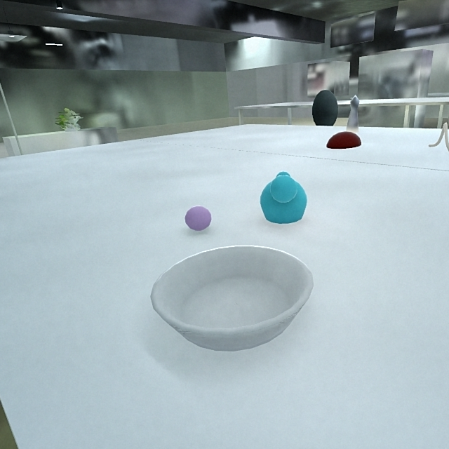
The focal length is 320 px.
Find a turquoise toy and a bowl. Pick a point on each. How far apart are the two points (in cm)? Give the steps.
Turquoise toy: pixel (288, 208), depth: about 33.2 cm
Bowl: pixel (241, 279), depth: about 23.6 cm
Offset in the image plane: about 7.1 cm
Depth offset = 33.2 - 23.6 = 9.6 cm
Total distance = sqrt(offset in the image plane^2 + depth offset^2) = sqrt(7.1^2 + 9.6^2) = 11.9 cm
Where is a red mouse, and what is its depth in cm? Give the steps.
Position in the image: (348, 138)
Edge pixels: (329, 139), (360, 139)
Size in the image = 360 - 329 = 31 px
Physical size: about 7.8 cm
Depth = focal length * physical size / size in the image = 320 * 7.8 / 31 = 80.5 cm
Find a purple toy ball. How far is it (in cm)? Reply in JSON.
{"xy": [198, 222], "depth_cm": 32.5}
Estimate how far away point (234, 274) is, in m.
0.242
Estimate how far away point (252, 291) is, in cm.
22.1
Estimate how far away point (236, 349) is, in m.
0.173
